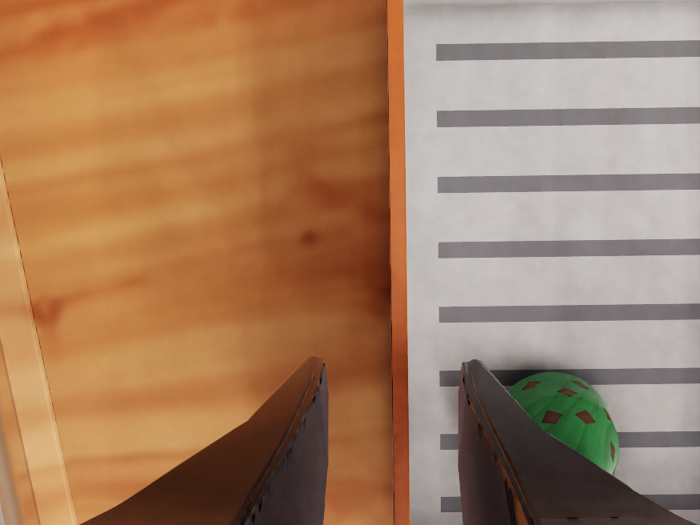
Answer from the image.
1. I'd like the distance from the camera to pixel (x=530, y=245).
About 8 inches
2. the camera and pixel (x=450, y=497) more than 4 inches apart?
Yes
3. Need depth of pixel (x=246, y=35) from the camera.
About 9 inches
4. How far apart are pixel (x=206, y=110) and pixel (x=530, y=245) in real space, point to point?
About 3 inches
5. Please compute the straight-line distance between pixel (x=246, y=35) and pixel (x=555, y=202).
About 3 inches
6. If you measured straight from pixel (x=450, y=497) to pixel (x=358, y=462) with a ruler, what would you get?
About 1 inch
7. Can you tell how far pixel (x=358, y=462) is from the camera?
About 9 inches
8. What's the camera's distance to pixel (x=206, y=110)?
About 9 inches
